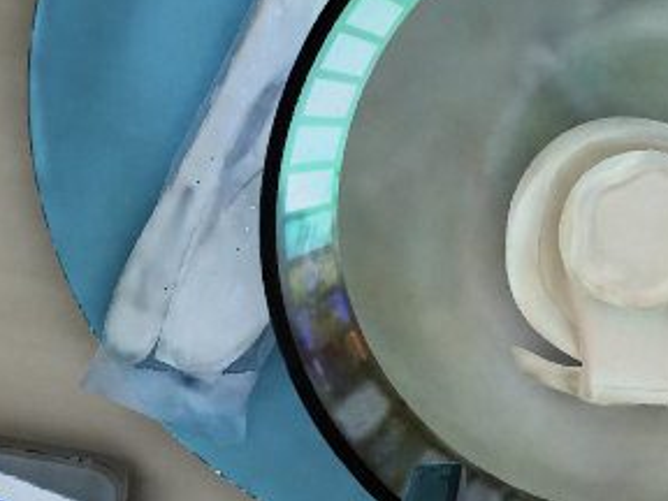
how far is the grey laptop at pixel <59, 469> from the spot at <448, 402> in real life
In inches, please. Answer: 5.1 in
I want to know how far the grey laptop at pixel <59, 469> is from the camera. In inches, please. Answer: 13.8 in
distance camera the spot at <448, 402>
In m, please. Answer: 0.301 m
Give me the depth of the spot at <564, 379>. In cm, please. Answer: 30.4 cm
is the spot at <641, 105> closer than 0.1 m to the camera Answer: no
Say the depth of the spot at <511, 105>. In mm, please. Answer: 302 mm
